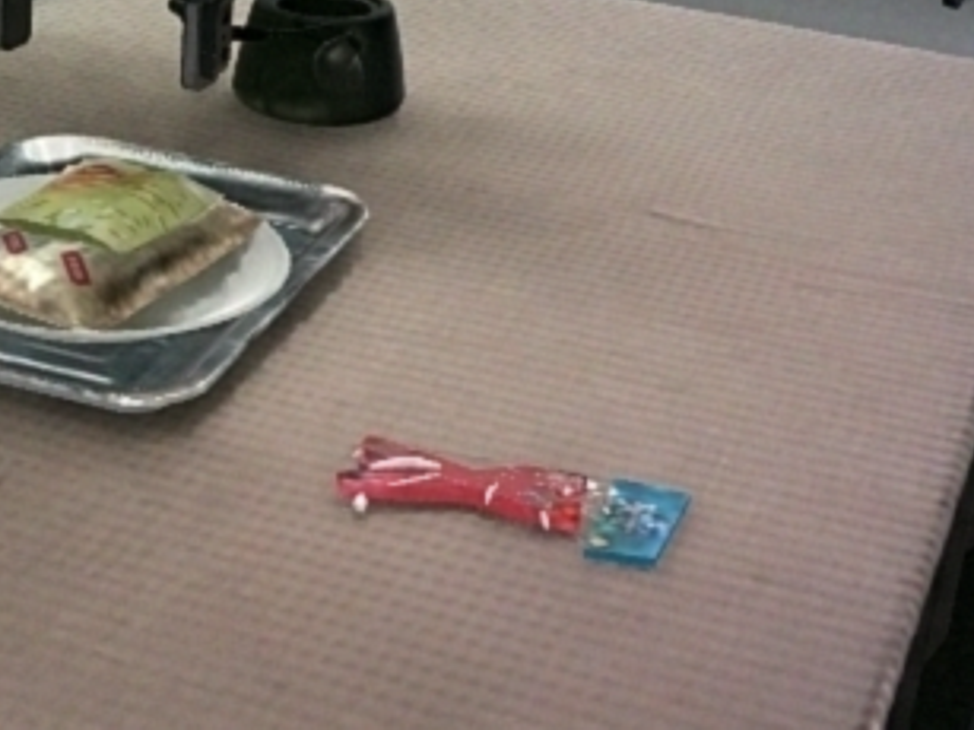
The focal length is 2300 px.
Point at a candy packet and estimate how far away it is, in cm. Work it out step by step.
Pixel: (582, 522)
Edges: (336, 469), (672, 531)
Span in pixels = √((672 − 336)² + (531 − 469)²) = 342 px
Real span ≈ 12.8 cm
Distance from the camera = focal length × real span / span in pixels = 2300 × 12.8 / 342 = 86.1 cm
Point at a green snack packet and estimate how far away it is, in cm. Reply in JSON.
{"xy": [147, 207], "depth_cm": 100.0}
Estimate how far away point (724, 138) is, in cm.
128.8
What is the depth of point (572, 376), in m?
0.99
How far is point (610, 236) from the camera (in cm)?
114.3
